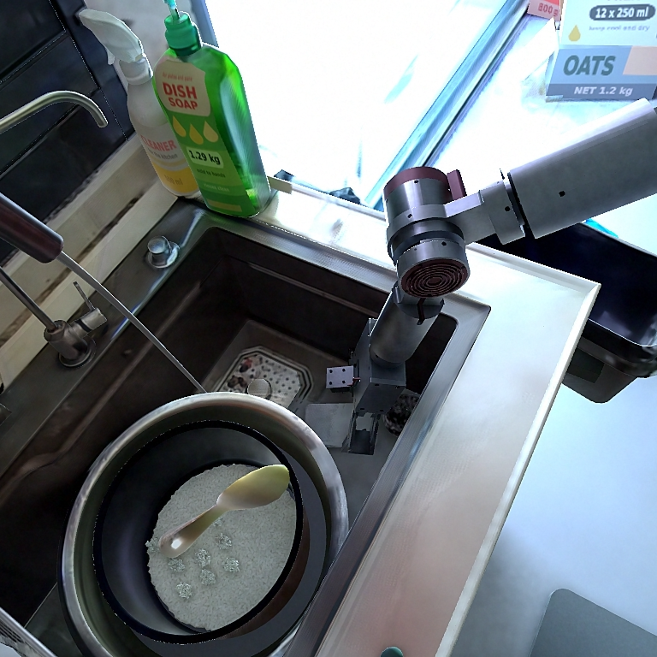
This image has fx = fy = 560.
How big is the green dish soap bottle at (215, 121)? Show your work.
True size ≈ 21.3 cm
Edge pixels: (185, 56), (258, 213)
Size in the image = √((258 − 185)² + (213 − 56)²) = 173 px
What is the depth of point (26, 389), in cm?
64.8
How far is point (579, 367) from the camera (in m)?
0.71
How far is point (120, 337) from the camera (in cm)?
68.0
